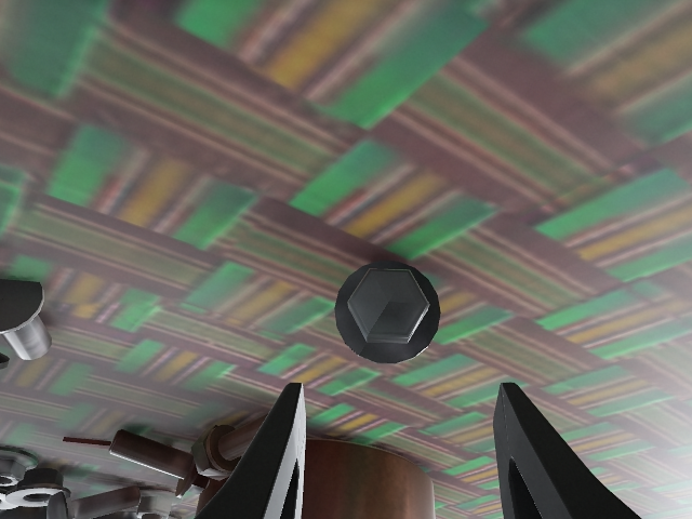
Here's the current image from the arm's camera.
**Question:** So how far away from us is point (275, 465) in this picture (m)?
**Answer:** 0.097 meters.

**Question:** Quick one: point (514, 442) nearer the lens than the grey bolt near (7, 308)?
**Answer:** Yes.

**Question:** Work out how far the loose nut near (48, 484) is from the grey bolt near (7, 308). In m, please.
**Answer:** 0.157 meters.

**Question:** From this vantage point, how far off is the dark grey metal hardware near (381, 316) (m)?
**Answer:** 0.132 meters.

